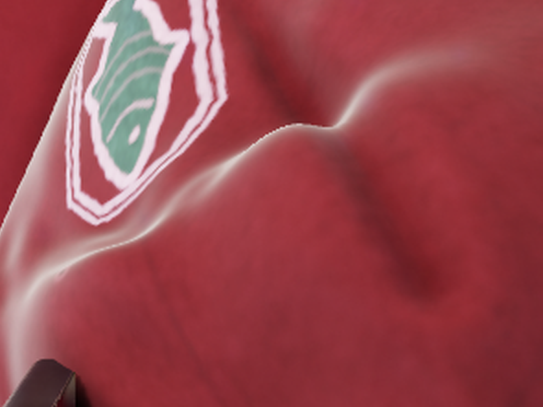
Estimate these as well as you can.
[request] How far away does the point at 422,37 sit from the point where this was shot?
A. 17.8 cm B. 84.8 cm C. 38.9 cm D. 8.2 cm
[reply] A
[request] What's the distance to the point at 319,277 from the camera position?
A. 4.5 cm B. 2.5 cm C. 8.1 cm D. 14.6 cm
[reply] D
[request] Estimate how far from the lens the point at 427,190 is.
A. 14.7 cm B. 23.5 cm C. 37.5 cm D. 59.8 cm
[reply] A
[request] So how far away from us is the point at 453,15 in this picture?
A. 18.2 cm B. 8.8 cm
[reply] A
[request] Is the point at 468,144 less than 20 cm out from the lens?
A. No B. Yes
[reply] B
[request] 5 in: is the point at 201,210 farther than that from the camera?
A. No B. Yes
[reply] B
